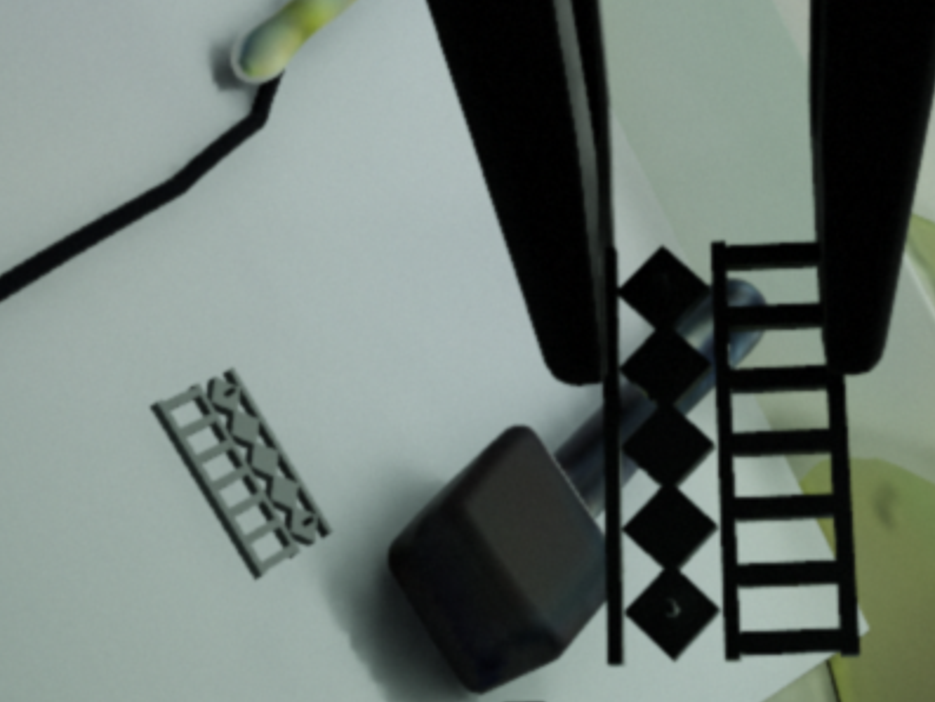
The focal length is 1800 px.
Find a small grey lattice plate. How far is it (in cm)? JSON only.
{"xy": [234, 429], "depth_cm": 25.6}
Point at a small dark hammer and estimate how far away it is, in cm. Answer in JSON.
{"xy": [528, 535], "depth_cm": 26.8}
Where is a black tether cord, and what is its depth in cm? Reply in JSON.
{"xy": [260, 111], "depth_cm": 29.1}
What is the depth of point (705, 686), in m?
0.316
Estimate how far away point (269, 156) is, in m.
0.292
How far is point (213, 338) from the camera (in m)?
0.264
